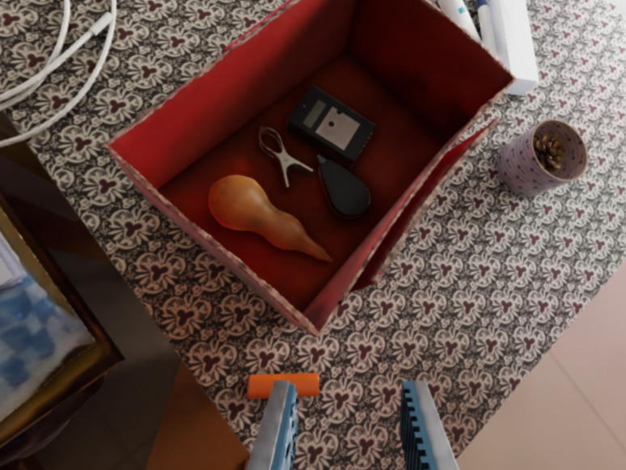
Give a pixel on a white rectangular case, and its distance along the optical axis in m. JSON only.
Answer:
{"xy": [510, 45], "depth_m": 0.410}

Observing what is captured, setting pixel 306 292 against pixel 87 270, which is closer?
pixel 306 292

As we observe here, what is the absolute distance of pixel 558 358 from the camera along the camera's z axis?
1.158 meters

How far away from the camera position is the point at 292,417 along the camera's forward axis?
0.121m

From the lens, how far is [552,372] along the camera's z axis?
3.756 feet

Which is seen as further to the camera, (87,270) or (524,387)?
(524,387)

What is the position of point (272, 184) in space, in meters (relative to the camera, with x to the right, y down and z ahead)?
(-0.042, -0.055, 0.359)

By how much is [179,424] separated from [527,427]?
1107mm

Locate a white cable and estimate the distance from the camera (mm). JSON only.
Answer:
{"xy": [31, 82], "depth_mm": 334}

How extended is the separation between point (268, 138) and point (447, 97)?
0.660 ft

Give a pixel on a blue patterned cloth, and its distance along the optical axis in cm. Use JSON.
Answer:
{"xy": [15, 345], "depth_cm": 31.1}

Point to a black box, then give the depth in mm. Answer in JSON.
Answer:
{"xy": [339, 125], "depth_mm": 358}

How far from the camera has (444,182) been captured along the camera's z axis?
252 millimetres

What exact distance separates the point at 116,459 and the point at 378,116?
1.081 m

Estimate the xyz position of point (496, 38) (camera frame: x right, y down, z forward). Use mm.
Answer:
(251, -268, 424)

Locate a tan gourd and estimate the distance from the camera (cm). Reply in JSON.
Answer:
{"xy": [243, 209], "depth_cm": 30.2}

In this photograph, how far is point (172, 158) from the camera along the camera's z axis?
31.1cm

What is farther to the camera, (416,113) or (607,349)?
(607,349)

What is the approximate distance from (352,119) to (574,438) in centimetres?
142.9

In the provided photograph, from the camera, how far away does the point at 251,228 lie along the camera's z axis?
1.046 feet

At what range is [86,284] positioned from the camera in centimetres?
100.4

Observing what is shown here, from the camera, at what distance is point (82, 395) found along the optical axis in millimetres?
806
